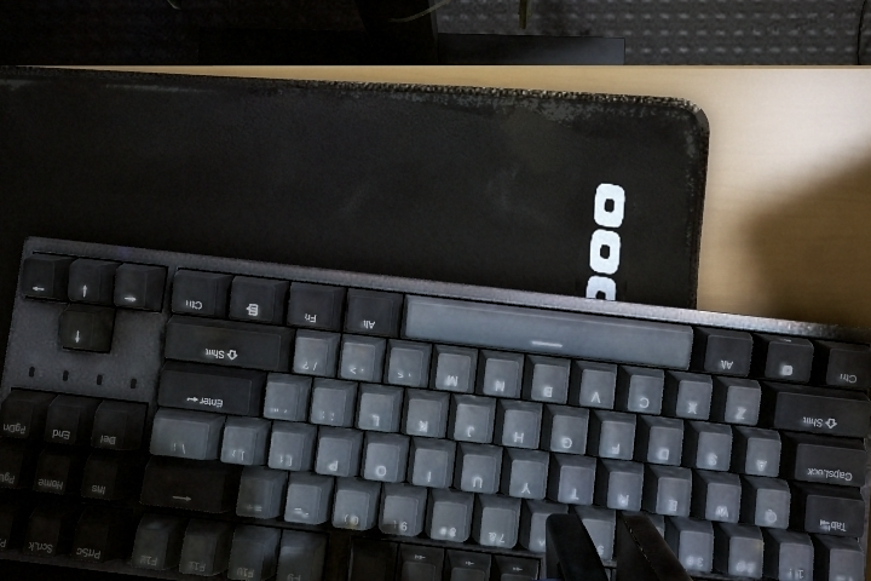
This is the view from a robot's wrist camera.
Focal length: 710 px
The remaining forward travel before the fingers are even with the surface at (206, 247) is 162 mm.
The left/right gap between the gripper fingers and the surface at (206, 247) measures 141 mm left.
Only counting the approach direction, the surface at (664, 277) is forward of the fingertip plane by 154 mm.
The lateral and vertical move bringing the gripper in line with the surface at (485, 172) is 18 mm left and 96 mm up.
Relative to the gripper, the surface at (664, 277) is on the right.
